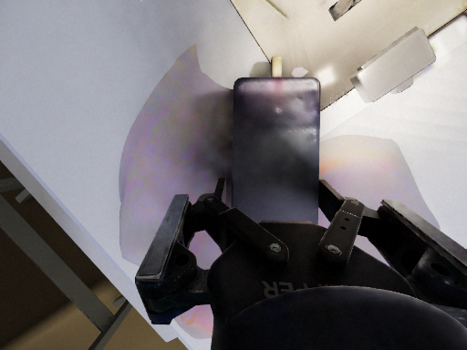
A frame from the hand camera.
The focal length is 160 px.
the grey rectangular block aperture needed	4.0 centimeters
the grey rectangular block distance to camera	14.1 centimeters
